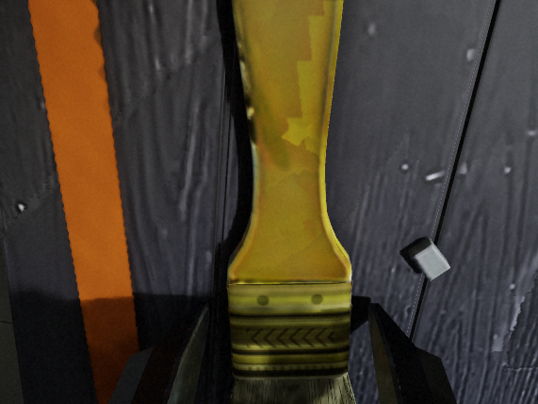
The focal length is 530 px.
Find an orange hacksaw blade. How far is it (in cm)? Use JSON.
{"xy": [73, 72], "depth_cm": 12.7}
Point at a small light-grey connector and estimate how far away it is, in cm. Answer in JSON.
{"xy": [428, 253], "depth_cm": 14.5}
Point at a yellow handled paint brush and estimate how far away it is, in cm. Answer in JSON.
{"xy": [280, 77], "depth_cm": 12.1}
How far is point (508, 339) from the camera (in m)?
0.165
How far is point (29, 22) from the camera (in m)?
0.124
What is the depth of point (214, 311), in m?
0.162
